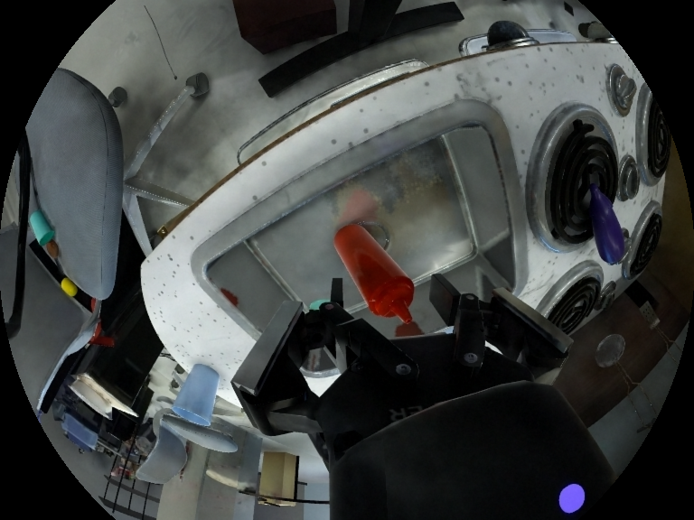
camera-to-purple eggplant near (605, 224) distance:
0.11 m
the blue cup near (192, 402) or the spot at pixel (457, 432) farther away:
the blue cup near (192, 402)
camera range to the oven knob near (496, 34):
0.11 m
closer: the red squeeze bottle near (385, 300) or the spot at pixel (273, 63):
the red squeeze bottle near (385, 300)
